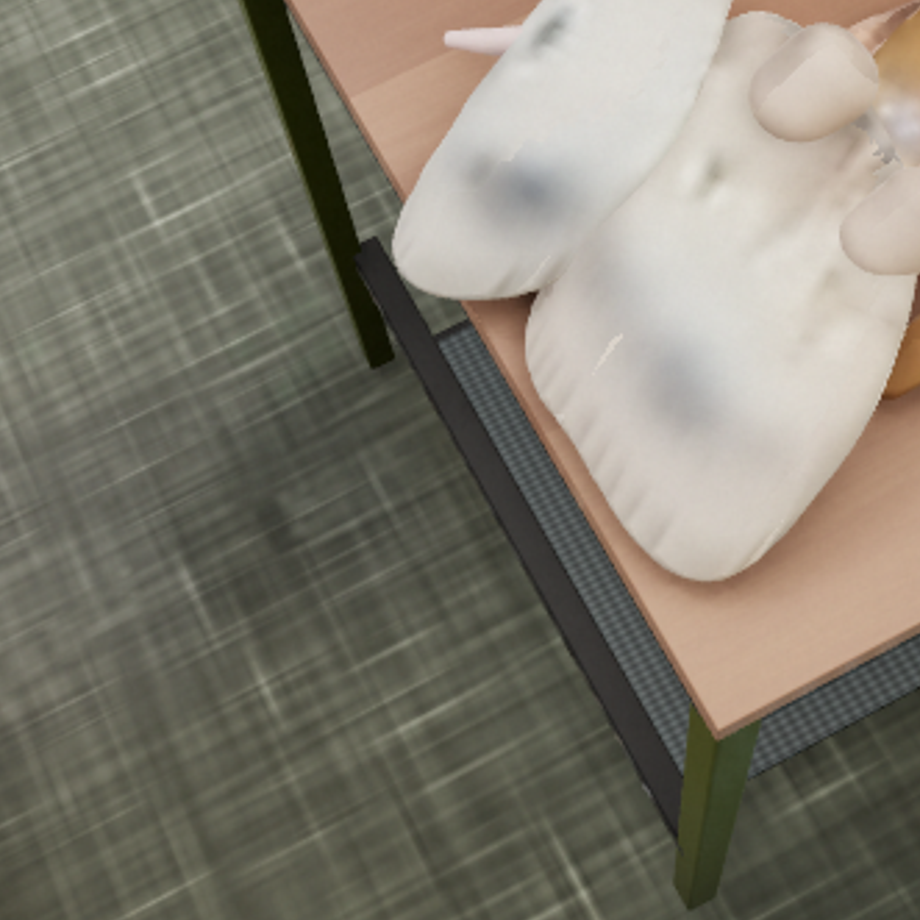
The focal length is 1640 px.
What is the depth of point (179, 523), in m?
1.137
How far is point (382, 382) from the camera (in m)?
1.165
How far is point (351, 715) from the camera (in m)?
1.069
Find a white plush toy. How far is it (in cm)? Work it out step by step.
Position in the image: (654, 257)
Opposite edges: (517, 28), (864, 425)
Size in the image = √((864 - 517)² + (425 - 28)²) = 527 px
True size ≈ 20.2 cm
Depth = focal length · true size / size in the image = 1640 · 20.2 / 527 = 62.9 cm
